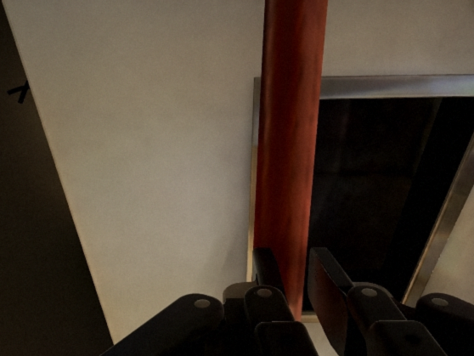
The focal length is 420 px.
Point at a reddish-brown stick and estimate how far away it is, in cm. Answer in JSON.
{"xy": [302, 58], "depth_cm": 14.4}
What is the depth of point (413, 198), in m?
0.417
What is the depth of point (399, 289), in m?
0.451
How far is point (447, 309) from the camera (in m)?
0.113
